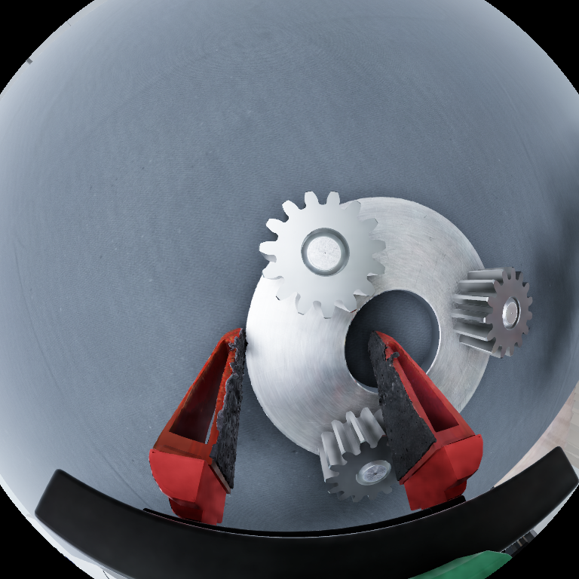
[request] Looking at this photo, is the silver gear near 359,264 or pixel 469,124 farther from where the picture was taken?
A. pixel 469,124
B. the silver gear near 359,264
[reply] A. pixel 469,124
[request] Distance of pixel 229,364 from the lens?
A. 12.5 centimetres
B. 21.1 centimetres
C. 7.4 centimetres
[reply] C. 7.4 centimetres
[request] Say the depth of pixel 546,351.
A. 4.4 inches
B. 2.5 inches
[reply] A. 4.4 inches
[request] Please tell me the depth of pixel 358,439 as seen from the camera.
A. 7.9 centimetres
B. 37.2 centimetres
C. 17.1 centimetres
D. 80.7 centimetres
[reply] A. 7.9 centimetres
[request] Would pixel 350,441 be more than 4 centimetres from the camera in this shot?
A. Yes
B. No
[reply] A. Yes
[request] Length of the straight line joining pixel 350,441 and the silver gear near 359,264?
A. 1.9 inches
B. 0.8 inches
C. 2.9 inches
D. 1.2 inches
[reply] C. 2.9 inches
